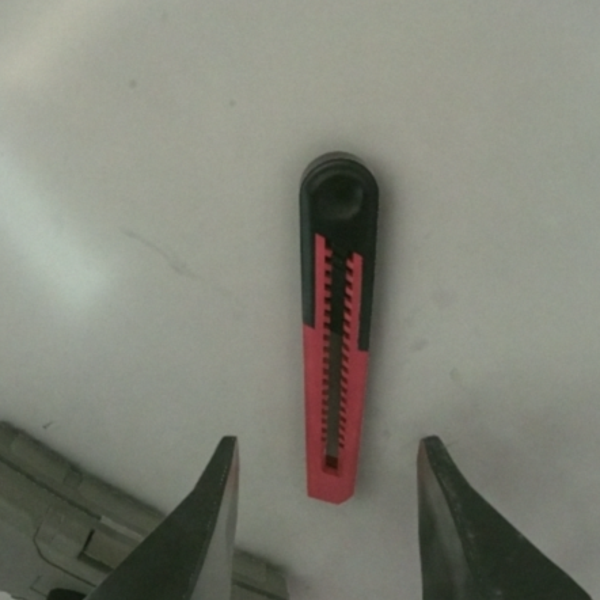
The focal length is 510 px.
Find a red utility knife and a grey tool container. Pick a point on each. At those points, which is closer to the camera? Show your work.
Red utility knife: pixel (341, 196), depth: about 15.8 cm
Grey tool container: pixel (25, 535), depth: about 18.7 cm
Depths: 15.8 < 18.7
Closer to the camera: red utility knife
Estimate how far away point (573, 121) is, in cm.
15.6
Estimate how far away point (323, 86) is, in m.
0.157
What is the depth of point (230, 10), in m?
0.148
